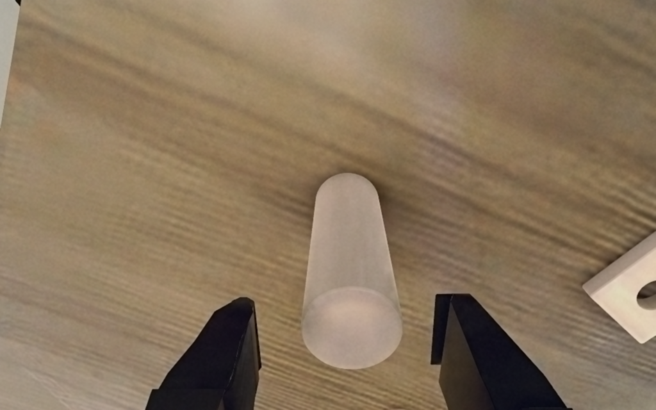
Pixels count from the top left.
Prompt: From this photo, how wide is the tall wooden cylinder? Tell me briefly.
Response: The tall wooden cylinder: about 1 inch.

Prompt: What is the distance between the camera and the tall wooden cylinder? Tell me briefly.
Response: It's about 5 inches away.

